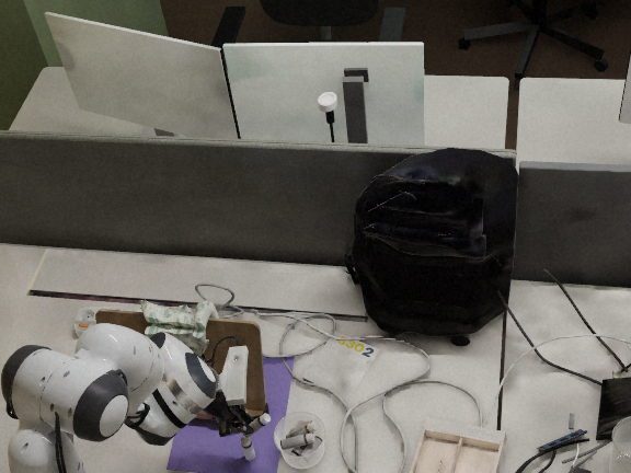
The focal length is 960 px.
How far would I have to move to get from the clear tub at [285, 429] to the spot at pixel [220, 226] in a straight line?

approx. 62 centimeters

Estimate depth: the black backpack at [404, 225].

approx. 216 centimeters

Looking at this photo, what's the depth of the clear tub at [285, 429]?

approx. 222 centimeters

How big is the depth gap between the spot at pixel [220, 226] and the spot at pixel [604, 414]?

approx. 39 centimeters

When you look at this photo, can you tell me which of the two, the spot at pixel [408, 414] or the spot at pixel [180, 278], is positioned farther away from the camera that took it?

the spot at pixel [180, 278]

